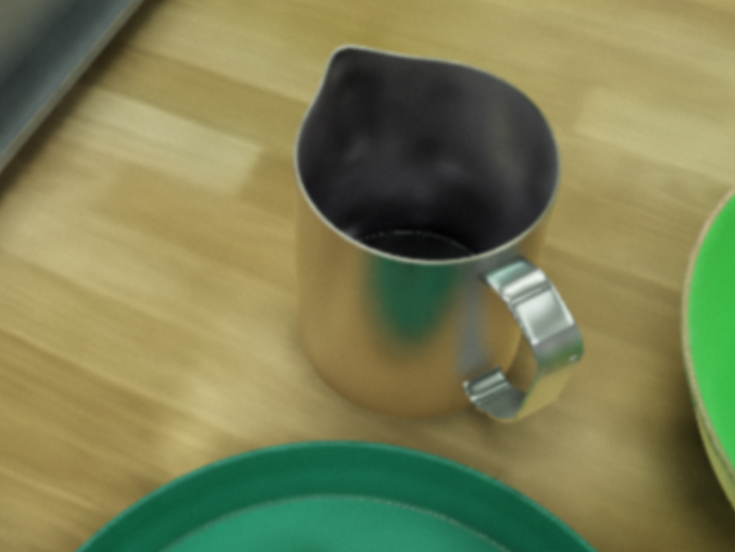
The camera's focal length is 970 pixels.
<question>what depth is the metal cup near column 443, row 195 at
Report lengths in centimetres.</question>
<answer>32.4</answer>
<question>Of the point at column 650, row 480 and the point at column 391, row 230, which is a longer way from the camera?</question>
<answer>point at column 391, row 230</answer>
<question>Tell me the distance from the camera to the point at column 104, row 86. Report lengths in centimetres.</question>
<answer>38.1</answer>
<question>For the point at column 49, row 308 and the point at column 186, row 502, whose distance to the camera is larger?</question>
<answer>point at column 49, row 308</answer>
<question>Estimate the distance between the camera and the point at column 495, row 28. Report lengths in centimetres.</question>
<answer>40.3</answer>
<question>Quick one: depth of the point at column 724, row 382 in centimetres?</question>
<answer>29.7</answer>
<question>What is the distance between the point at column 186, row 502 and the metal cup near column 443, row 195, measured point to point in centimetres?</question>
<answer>12.9</answer>
